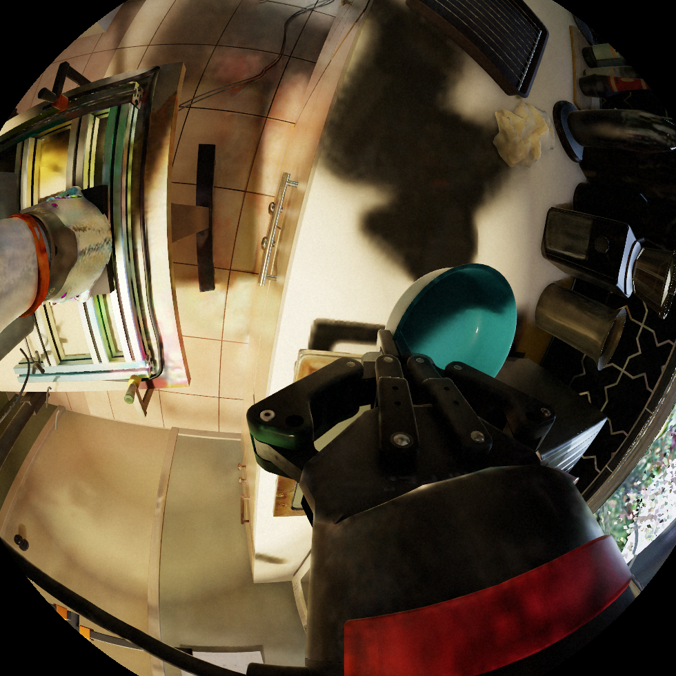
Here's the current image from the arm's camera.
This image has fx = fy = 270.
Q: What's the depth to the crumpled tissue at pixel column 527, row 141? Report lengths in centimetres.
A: 28.1
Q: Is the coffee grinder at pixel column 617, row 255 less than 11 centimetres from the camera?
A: No
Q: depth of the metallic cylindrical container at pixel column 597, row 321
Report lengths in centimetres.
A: 33.4
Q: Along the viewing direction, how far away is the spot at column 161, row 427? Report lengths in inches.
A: 54.0
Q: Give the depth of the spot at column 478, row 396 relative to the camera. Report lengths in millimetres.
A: 120
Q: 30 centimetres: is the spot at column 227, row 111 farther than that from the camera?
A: Yes
